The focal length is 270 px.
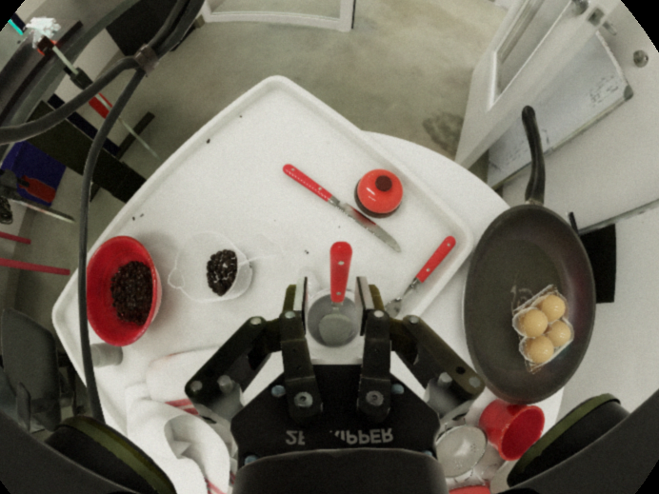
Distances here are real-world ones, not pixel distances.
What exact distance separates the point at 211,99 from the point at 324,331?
149.1 centimetres

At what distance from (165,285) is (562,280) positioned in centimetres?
68.5

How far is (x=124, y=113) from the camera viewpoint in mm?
1275

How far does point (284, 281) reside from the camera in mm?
363

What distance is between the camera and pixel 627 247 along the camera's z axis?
358 mm

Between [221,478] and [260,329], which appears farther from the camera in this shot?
[221,478]

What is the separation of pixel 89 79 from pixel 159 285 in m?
0.329

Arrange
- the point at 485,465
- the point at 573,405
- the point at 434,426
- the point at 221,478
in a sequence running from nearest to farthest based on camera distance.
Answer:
the point at 434,426 → the point at 221,478 → the point at 485,465 → the point at 573,405

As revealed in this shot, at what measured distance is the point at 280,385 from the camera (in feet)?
0.341

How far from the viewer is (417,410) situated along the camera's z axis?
0.090 meters

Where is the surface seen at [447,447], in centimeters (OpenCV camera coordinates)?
(18.7, 31.1, 31.3)

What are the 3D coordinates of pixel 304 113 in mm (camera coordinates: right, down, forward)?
(-42, -226, 420)

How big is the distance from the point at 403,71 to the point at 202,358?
66.66 inches

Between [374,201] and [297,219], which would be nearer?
[374,201]

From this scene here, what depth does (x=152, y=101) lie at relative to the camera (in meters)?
1.288

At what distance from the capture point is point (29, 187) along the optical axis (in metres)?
0.254

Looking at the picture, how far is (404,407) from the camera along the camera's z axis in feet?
0.301
